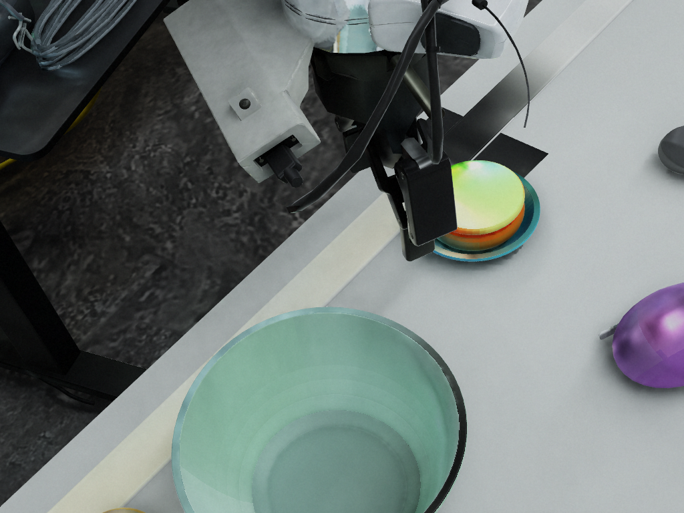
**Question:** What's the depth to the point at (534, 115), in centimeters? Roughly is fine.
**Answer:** 74

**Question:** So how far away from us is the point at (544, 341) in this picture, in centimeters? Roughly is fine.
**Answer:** 60

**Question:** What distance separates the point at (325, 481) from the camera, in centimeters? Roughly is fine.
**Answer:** 55

